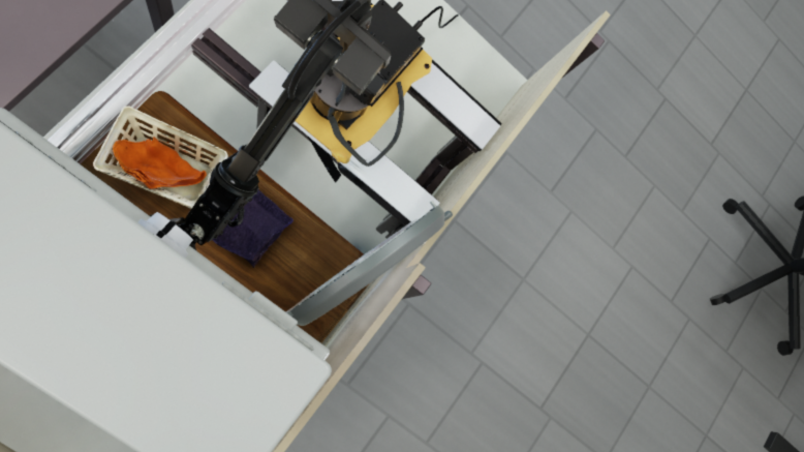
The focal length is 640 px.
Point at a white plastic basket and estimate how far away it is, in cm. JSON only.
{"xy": [194, 190], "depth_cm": 97.8}
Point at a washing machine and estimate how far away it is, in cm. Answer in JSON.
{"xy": [37, 305], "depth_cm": 49.0}
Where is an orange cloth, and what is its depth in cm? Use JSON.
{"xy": [141, 161], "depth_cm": 92.9}
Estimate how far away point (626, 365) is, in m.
2.234
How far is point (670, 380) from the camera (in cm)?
229.4
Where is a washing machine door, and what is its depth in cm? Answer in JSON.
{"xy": [391, 249], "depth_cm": 73.7}
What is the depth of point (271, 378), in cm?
54.7
